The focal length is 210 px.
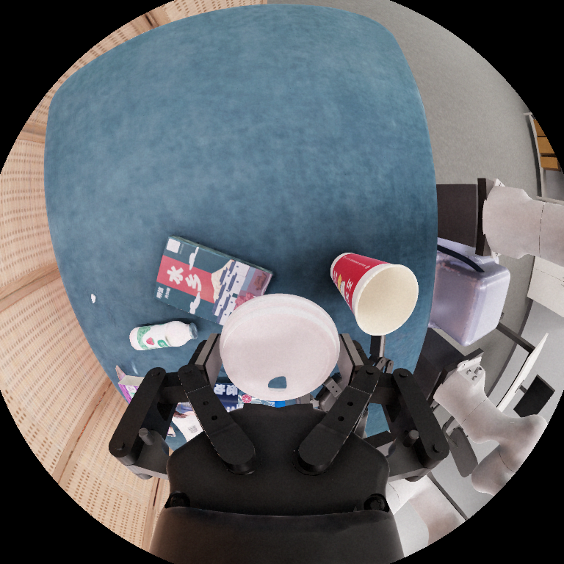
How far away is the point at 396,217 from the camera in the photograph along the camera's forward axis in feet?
0.906

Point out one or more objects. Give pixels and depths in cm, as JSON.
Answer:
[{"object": "red paper cup", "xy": [396, 294], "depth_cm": 22.5}, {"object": "flat box", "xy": [187, 279], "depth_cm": 25.8}]

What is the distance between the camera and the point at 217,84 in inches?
7.27

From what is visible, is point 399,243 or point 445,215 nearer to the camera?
point 399,243

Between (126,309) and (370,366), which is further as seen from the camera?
(126,309)

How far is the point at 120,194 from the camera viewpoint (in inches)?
8.64

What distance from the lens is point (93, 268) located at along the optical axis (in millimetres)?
248

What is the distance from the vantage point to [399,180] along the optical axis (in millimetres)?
257

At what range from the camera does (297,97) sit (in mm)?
205

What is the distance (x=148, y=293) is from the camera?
0.275m

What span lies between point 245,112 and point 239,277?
0.225m

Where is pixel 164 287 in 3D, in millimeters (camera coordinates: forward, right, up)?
(257, -162, -8)

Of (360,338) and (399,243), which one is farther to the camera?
(360,338)

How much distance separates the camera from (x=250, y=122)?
0.699 feet

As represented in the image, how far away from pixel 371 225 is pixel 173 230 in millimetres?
280

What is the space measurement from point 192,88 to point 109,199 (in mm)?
202

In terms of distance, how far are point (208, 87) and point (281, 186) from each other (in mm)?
188

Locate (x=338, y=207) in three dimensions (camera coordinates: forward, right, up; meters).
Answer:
(0.264, 0.077, 0.102)
